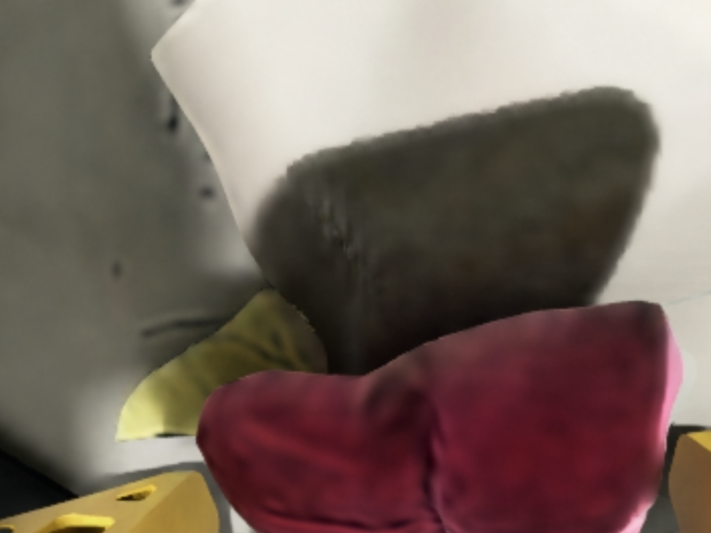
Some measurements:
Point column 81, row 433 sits 7 centimeters from the gripper's fingertips.
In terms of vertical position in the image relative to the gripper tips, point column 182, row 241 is further up.
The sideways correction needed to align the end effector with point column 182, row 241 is 4 centimeters to the left.
